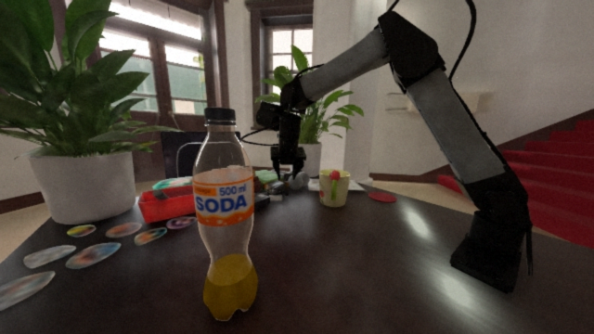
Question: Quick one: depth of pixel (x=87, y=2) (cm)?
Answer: It's about 35.2 centimetres away.

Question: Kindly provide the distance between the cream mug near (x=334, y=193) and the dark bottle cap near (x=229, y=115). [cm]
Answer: 34.3 centimetres or so.

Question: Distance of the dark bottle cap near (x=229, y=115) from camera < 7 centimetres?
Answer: no

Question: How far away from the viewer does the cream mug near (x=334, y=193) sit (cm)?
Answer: Depth: 45.1 centimetres.

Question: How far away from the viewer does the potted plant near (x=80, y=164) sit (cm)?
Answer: It's roughly 36.4 centimetres from the lens.

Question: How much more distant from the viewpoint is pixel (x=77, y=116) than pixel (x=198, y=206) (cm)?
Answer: Just about 17.5 centimetres.

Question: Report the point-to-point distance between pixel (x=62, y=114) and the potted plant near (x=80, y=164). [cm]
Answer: Looks like 11.0 centimetres.

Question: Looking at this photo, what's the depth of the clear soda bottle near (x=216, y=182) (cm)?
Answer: That's 16.4 centimetres.

